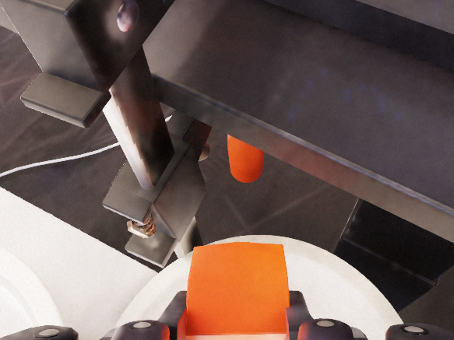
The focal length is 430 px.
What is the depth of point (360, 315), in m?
0.216
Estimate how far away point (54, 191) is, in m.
1.080
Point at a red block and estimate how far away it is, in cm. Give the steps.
Position in the image: (232, 274)
Opposite edges: (187, 295), (289, 300)
Apparent size = sqrt((289 - 187)**2 + (300 - 295)**2) = 102 px
True size ~ 2.9 cm
Distance from the camera = focal length * true size / apparent size = 430 * 2.9 / 102 = 12.2 cm
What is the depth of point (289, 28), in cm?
13.6
